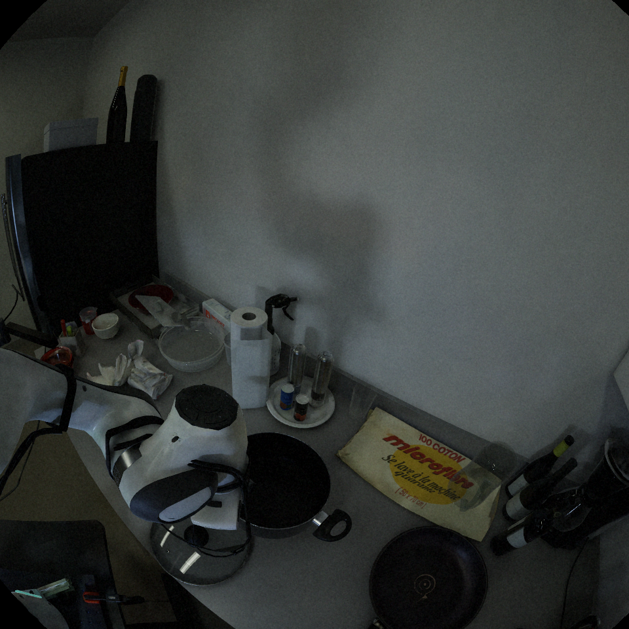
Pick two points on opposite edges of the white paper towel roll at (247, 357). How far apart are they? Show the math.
True size ≈ 11.4 cm
Opposite edges: (231, 357), (271, 357)
Size in pixels = 271 − 231 = 40 px
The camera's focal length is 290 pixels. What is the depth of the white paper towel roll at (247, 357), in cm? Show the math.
Distance = focal length × true size / size in pixels = 290 × 11.4 / 40 = 82.7 cm
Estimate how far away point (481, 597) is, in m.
0.389
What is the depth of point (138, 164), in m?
1.014
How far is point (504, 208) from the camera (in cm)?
54.1
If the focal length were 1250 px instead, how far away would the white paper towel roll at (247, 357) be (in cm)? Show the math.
Distance = focal length × true size / size in pixels = 1250 × 11.4 / 40 = 356.2 cm
